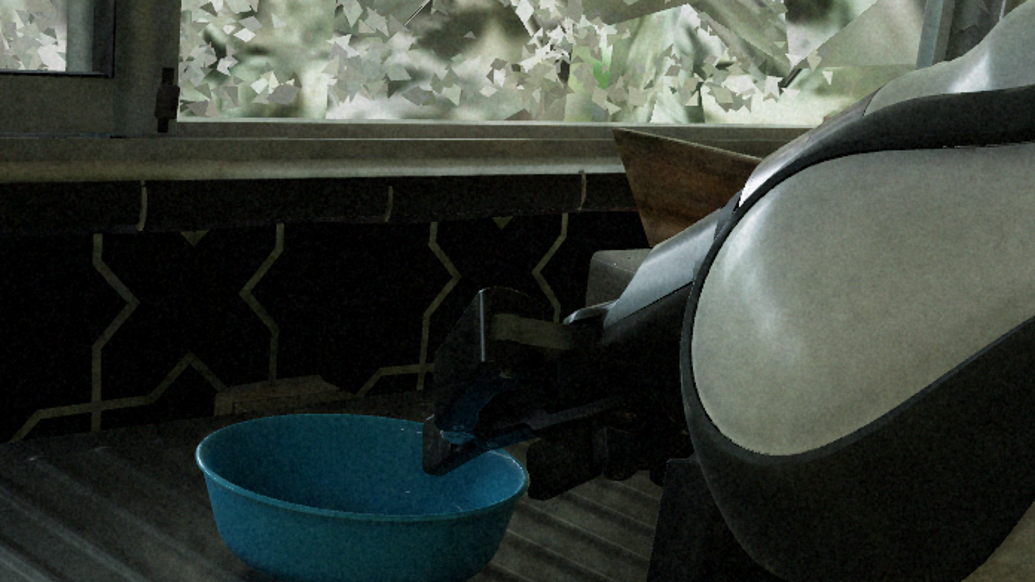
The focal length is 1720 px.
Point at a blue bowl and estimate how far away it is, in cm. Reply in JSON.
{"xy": [341, 532], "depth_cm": 55.8}
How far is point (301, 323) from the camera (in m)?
0.97
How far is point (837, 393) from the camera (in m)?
0.32
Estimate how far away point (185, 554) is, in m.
0.61
